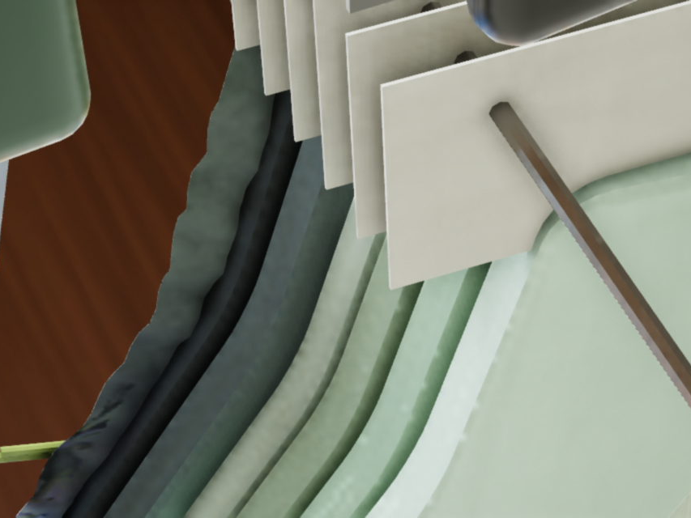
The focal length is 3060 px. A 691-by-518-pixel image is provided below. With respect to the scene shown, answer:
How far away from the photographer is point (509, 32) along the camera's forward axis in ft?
1.007

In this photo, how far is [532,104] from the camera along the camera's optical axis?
1.481 ft

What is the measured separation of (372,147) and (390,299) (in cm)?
5.4

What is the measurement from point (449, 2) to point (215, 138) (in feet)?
0.246

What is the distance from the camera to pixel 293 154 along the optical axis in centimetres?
53.0

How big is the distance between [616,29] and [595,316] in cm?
6.0

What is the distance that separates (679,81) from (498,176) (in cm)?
3.1

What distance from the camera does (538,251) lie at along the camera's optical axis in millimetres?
474

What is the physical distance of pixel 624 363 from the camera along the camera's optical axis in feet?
1.644

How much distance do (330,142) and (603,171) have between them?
0.043 m

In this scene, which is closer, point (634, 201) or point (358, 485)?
point (634, 201)

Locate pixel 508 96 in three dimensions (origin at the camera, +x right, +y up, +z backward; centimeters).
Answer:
(2.4, 2.4, -44.8)

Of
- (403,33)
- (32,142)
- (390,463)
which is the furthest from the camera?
(390,463)

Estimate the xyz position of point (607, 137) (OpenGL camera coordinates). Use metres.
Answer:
(0.040, 0.018, -0.463)

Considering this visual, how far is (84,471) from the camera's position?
588 mm

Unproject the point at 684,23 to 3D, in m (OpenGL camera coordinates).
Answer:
(0.050, 0.035, -0.452)

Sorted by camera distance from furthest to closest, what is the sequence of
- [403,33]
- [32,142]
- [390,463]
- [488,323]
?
1. [390,463]
2. [488,323]
3. [403,33]
4. [32,142]

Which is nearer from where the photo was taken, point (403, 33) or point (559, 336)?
point (403, 33)

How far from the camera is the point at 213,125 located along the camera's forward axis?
0.526 m

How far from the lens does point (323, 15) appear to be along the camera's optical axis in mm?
458

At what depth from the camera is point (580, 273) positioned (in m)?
0.480

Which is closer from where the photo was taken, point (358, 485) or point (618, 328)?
point (618, 328)
